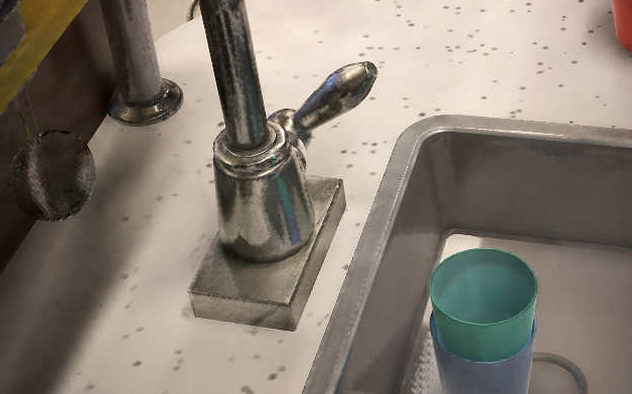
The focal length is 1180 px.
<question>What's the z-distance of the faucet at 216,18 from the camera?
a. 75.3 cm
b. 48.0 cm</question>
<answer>b</answer>
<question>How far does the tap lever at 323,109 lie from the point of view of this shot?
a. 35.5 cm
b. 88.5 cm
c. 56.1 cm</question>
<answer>c</answer>
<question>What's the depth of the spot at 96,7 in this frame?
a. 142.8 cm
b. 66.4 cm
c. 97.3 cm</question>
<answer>b</answer>
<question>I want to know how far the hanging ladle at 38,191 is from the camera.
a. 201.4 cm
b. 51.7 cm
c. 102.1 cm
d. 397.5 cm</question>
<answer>b</answer>
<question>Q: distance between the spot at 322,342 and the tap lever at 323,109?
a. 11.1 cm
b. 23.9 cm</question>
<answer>a</answer>
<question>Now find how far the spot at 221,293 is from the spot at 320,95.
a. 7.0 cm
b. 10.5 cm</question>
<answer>b</answer>
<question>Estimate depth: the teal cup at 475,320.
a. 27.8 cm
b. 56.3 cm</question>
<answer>b</answer>
